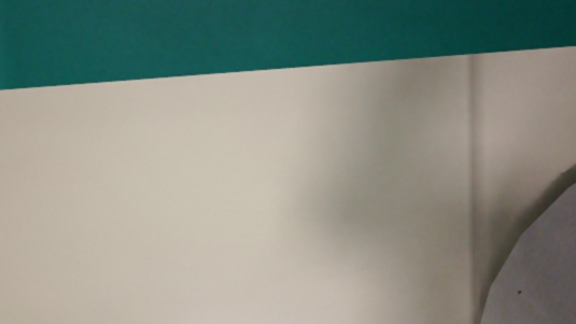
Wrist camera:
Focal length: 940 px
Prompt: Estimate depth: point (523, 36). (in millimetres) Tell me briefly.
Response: Maybe 191 millimeters.

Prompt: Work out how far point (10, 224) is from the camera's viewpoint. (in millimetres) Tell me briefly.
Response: Close to 1016 millimeters.

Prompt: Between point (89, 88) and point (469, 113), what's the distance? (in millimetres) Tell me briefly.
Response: Roughly 390 millimeters.

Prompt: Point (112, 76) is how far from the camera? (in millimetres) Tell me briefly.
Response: Maybe 195 millimeters.

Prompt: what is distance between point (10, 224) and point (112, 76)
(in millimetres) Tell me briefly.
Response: Estimated: 868 millimeters.

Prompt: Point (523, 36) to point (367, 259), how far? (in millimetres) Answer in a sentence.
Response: I'd say 842 millimeters.

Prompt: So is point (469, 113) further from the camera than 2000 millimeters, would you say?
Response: No

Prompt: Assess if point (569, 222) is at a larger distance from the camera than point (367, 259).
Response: No

